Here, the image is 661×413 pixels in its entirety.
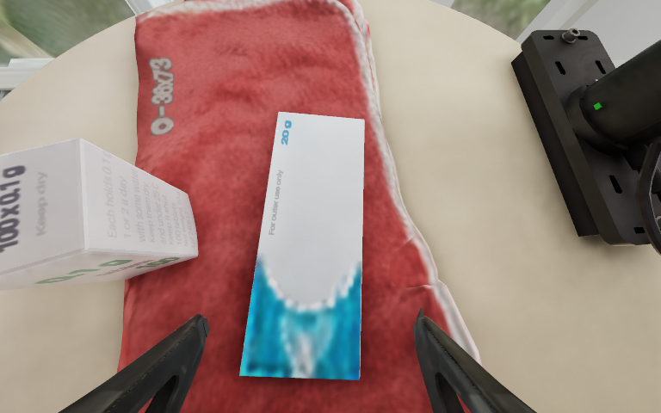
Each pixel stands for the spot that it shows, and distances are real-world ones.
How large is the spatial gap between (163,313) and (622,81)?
0.325 metres

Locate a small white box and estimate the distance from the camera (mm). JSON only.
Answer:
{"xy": [89, 234], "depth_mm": 68}

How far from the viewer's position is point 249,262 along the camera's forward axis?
13.1 cm

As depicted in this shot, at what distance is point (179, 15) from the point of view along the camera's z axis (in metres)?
0.180

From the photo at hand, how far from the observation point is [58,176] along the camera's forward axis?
7.1 cm

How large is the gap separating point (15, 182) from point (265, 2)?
0.220m

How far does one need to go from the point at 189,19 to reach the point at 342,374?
0.290 meters

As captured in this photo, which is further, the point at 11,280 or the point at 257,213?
the point at 257,213

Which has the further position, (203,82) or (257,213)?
(203,82)

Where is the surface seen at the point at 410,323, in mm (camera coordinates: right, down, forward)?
(46, 68, 120)

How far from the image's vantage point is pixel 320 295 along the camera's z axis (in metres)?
0.113

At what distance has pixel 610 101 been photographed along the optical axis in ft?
0.482

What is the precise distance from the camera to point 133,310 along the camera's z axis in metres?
0.114

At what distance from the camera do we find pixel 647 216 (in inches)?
4.82

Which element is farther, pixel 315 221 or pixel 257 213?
pixel 257 213

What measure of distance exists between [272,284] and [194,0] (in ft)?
0.811

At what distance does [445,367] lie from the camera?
0.238 ft

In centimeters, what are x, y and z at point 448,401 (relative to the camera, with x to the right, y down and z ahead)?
(4.3, 7.2, 7.6)
